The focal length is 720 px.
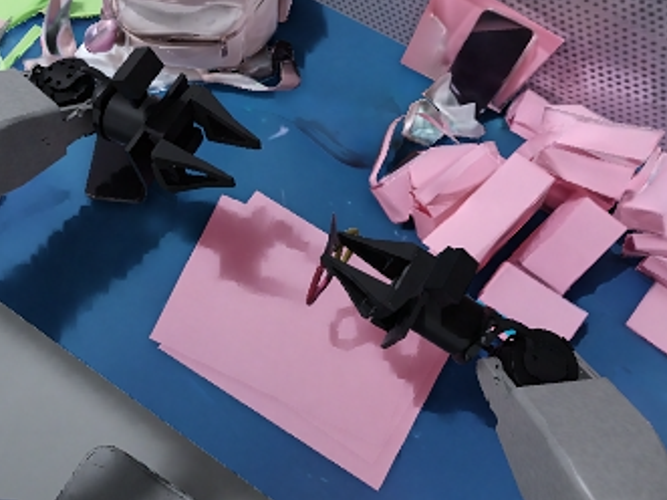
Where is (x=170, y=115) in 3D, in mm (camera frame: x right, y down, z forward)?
(-158, -129, 677)

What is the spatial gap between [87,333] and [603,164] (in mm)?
636

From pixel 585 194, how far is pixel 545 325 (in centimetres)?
16.3

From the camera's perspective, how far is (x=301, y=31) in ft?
3.397

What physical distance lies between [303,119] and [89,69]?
354 millimetres

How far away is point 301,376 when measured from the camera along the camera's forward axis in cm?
86.2

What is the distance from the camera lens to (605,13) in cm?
85.5

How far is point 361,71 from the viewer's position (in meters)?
1.023

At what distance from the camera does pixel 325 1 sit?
104.8cm

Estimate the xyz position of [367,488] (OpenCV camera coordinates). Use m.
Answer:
(0.033, 0.263, 0.836)

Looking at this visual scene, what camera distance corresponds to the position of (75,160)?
92.5 centimetres

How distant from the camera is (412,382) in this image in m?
0.878

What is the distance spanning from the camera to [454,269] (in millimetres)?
636

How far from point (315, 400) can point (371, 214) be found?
0.814ft

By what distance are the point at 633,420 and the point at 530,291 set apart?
271mm

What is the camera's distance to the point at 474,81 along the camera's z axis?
0.977 meters

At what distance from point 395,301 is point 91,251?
0.412 metres

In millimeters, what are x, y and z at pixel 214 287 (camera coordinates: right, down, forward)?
(-148, 46, 884)
